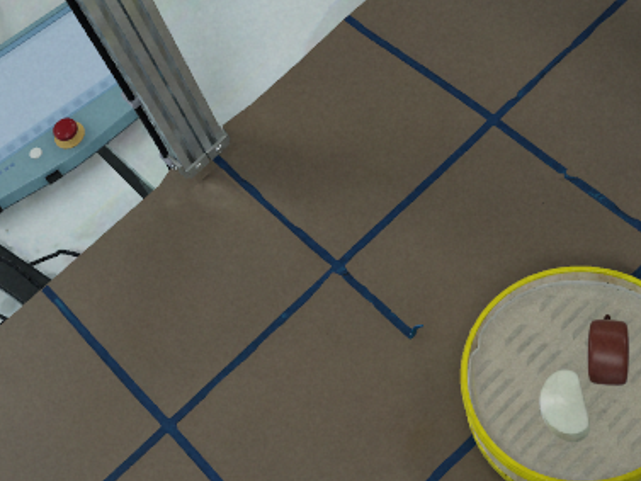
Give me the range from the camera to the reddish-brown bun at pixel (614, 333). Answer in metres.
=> 1.1 m
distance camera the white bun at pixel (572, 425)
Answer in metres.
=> 1.0 m
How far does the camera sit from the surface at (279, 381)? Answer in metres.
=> 1.2 m
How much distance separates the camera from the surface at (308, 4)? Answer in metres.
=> 1.5 m
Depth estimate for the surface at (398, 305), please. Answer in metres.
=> 1.2 m
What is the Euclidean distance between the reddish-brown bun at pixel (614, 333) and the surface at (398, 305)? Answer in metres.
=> 0.2 m
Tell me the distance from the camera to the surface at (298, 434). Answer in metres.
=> 1.2 m
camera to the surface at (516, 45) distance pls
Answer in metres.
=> 1.3 m
